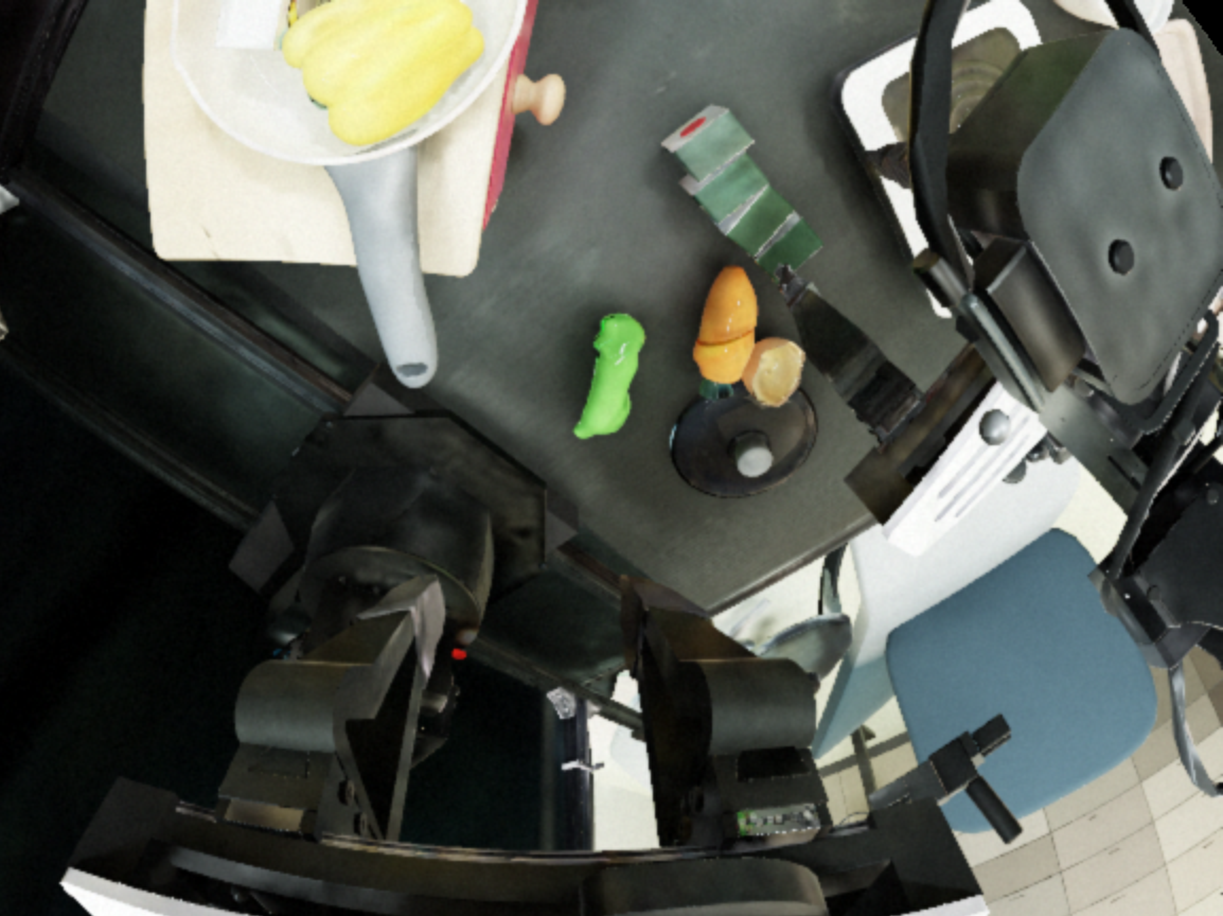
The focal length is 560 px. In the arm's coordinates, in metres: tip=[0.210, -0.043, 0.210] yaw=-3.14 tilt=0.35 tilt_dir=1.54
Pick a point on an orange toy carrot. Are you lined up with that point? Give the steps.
Orange toy carrot: at (709, 357)
Where the gripper would land: (543, 293)
Gap right in the picture ≈ 0.099 m
Gap up in the picture ≈ -0.024 m
Picture right, in the arm's axes = (cos(yaw), sin(yaw)) = (cos(-3.14), sin(-3.14)) = (-1.000, -0.002)
Picture up, in the arm's axes = (-sin(yaw), cos(yaw)) = (0.002, -1.000)
Move = gap right · picture right + gap up · picture up = 0.099 · (-1.000, -0.002) + (-0.024) · (0.002, -1.000) = (-0.099, 0.024) m
Goal = tip + move = (0.210, -0.043) + (-0.099, 0.024) = (0.111, -0.019) m
Length of the move = √((-0.099)² + 0.024²) = 0.102 m
Lined up (within 0.02 m)? 0.102 ≥ 0.02, so no
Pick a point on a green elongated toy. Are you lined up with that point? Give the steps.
Green elongated toy: at (613, 365)
Where the gripper would land: (543, 293)
Gap right in the picture ≈ 0.042 m
Gap up in the picture ≈ -0.033 m
Picture right, in the arm's axes = (cos(yaw), sin(yaw)) = (cos(-3.14), sin(-3.14)) = (-1.000, -0.002)
Picture up, in the arm's axes = (-sin(yaw), cos(yaw)) = (0.002, -1.000)
Move = gap right · picture right + gap up · picture up = 0.042 · (-1.000, -0.002) + (-0.033) · (0.002, -1.000) = (-0.042, 0.033) m
Goal = tip + move = (0.210, -0.043) + (-0.042, 0.033) = (0.168, -0.010) m
Length of the move = √((-0.042)² + 0.033²) = 0.053 m
Lined up (within 0.02 m)? 0.053 ≥ 0.02, so no
